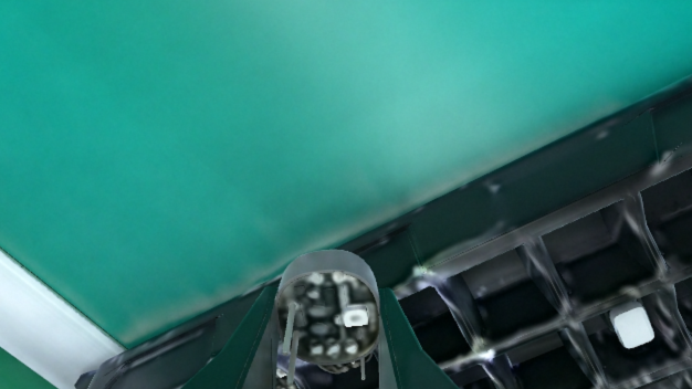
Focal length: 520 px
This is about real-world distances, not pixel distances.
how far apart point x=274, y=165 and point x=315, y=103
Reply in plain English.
That's roughly 2.8 centimetres.
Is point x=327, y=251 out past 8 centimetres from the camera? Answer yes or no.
yes
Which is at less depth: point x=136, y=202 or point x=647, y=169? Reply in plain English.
Point x=647, y=169, it seems.
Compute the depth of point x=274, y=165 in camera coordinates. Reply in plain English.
Roughly 19.1 centimetres.
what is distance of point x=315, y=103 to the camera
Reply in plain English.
Point x=315, y=103 sits about 18.1 centimetres away.
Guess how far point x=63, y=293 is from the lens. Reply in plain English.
Roughly 21.6 centimetres from the viewpoint.
